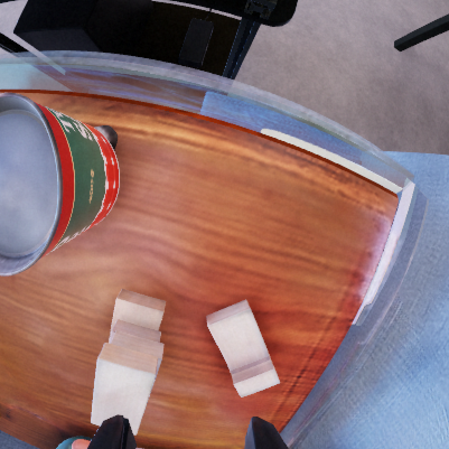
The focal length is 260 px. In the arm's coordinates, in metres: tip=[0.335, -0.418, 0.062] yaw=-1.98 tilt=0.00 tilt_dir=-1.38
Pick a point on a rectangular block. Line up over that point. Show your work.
Rectangular block: pixel (147, 309)
Where the gripper would land: (190, 337)
Offset right in the picture ≈ -0.027 m
Offset up in the picture ≈ 0.031 m
Picture right, in the arm's axes = (cos(yaw), sin(yaw)) = (cos(-1.98), sin(-1.98)) = (-0.398, -0.917)
Picture up, in the arm's axes = (-sin(yaw), cos(yaw)) = (0.917, -0.398)
Move = offset right × picture right + offset up × picture up = -0.027 × (-0.398, -0.917) + 0.031 × (0.917, -0.398) = (0.039, 0.012) m
New position = tip + move = (0.335, -0.418) + (0.039, 0.012) = (0.374, -0.406) m
Distance to move = √(0.039² + 0.012²) = 0.041 m
Lined up before the move (within 0.02 m)? 0.041 ≥ 0.02, so no
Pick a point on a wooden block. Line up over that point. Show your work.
Wooden block: pixel (252, 370)
Where the gripper would land: (190, 337)
Offset right in the picture ≈ 0.042 m
Offset up in the picture ≈ -0.013 m
Picture right, in the arm's axes = (cos(yaw), sin(yaw)) = (cos(-1.98), sin(-1.98)) = (-0.398, -0.917)
Picture up, in the arm's axes = (-sin(yaw), cos(yaw)) = (0.917, -0.398)
Move = offset right × picture right + offset up × picture up = 0.042 × (-0.398, -0.917) + (-0.013) × (0.917, -0.398) = (-0.029, -0.033) m
New position = tip + move = (0.335, -0.418) + (-0.029, -0.033) = (0.306, -0.451) m
Distance to move = √((-0.029)² + (-0.033)²) = 0.044 m
Lined up before the move (within 0.02 m)? 0.044 ≥ 0.02, so no
